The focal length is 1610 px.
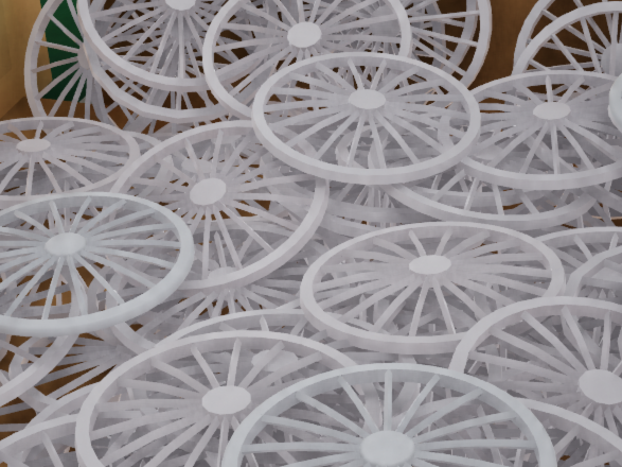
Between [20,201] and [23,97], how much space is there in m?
0.10

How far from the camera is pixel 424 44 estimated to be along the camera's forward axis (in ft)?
1.38

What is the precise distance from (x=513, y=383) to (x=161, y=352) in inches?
2.50

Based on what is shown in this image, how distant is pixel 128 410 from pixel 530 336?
3.27 inches

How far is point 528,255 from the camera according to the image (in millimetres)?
319

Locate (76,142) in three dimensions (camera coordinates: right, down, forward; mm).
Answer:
(-58, -22, 400)

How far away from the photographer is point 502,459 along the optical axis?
0.851 feet

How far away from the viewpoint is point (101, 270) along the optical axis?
0.36m

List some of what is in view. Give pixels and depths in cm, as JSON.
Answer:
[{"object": "white spoked disc", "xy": [391, 102], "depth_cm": 36.2}]

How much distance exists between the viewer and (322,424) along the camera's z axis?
0.898 ft

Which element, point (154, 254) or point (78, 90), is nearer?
point (154, 254)

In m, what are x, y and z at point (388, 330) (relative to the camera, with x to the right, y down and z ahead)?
(0.015, 0.019, 0.310)

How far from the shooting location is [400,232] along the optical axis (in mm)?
336

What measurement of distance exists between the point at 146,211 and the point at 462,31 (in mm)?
112

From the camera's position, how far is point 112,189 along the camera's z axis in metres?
0.36

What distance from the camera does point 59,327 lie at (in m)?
0.31

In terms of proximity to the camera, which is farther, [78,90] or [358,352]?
[78,90]

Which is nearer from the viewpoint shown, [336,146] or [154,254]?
[154,254]
